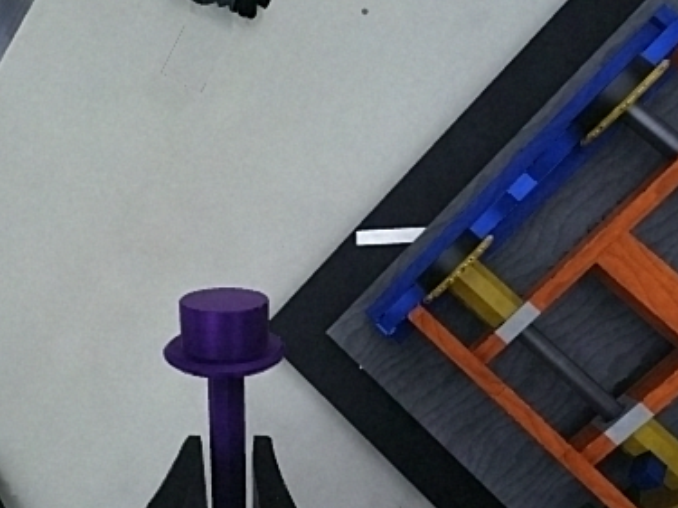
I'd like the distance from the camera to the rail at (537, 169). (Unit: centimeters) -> 28.8
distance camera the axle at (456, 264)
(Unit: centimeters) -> 25.9
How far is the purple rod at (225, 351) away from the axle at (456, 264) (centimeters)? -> 16.6
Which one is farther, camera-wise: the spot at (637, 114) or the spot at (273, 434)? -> spot at (273, 434)
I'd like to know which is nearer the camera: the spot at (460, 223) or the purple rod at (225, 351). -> purple rod at (225, 351)
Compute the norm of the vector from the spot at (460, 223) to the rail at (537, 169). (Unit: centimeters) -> 4.3
